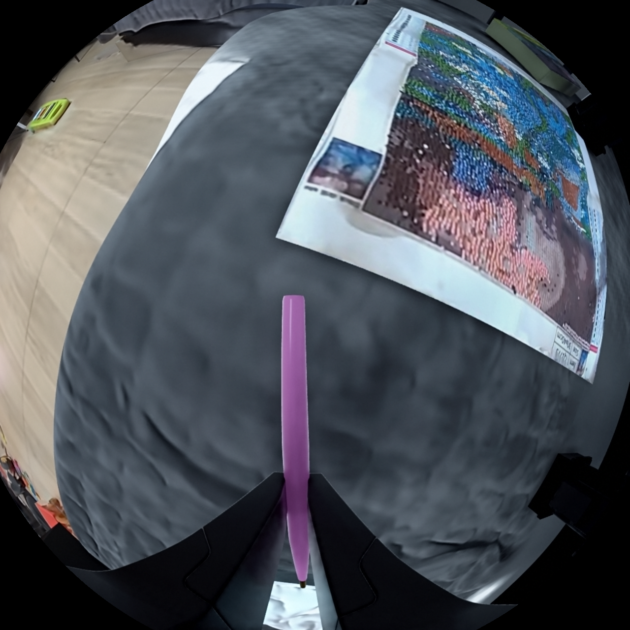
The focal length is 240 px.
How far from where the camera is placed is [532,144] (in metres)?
0.113

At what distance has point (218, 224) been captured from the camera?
11.7 cm

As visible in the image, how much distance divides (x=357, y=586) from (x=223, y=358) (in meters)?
0.109

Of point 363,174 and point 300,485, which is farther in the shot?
point 363,174

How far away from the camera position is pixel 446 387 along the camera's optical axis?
4.61 inches

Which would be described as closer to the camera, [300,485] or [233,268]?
[300,485]

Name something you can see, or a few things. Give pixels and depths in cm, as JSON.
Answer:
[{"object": "pink applicator pen", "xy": [293, 399], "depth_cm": 5.6}, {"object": "multicolour diamond painting canvas", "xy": [436, 182], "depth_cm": 10.9}]

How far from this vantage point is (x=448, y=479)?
115 mm

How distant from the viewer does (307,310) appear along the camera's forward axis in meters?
0.116

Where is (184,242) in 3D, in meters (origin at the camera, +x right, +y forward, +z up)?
(-0.071, 0.116, 0.040)

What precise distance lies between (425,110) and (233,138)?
0.127m

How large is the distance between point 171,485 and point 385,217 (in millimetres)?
201

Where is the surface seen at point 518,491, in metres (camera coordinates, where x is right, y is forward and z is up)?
(0.169, 0.113, -0.147)

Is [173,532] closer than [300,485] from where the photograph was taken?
No

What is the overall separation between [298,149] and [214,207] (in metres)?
0.059

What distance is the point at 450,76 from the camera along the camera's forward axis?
0.362 ft

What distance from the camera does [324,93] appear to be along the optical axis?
0.117 metres

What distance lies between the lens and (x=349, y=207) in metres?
0.107
